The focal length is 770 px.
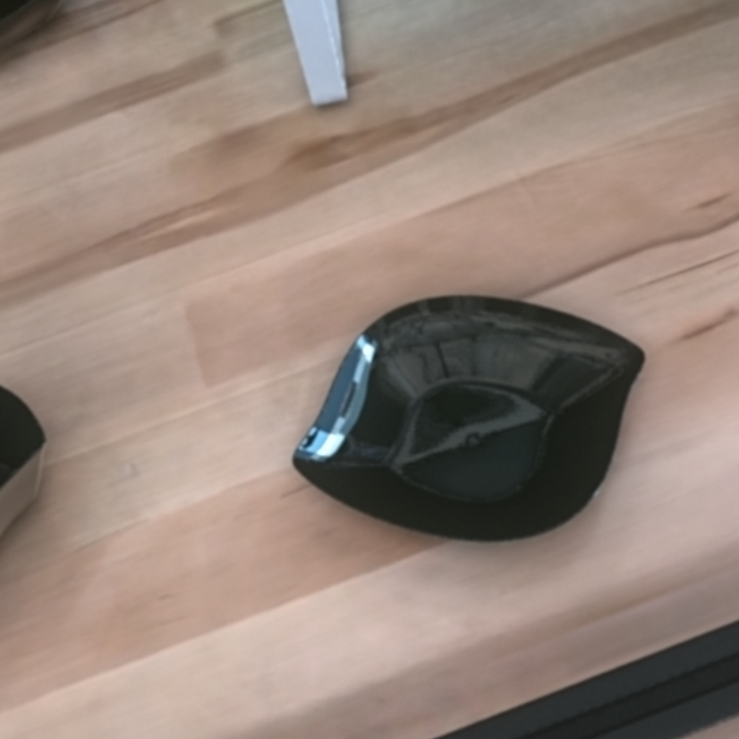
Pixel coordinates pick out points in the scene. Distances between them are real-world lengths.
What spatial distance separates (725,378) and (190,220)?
0.729 ft

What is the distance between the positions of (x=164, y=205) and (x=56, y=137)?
0.08 meters

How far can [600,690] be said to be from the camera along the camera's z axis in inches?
7.63

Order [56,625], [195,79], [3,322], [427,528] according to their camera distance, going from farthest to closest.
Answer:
[195,79] > [3,322] > [56,625] > [427,528]

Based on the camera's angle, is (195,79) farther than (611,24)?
Yes

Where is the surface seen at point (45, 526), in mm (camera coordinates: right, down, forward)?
(-113, 55, 269)

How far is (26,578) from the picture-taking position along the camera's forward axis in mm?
260

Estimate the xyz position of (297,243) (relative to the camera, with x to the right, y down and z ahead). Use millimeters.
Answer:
(-29, -52, 318)

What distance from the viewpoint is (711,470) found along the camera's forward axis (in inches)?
9.41

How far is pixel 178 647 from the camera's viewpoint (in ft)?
0.78

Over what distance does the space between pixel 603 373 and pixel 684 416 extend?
1.21 inches

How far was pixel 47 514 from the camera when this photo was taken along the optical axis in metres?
0.27

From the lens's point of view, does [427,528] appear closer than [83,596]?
Yes

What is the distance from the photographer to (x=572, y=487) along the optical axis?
229 mm

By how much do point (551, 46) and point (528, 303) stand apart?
0.537 ft

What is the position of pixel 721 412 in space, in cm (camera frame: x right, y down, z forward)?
(11.4, 1.4, 24.8)

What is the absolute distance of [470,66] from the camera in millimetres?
356

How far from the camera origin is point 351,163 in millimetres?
336

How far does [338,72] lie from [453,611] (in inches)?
9.24

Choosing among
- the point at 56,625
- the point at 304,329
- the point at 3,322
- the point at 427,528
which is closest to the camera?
the point at 427,528

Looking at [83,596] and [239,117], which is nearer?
[83,596]

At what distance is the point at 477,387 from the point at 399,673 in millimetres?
98

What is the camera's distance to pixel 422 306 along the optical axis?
0.26 meters
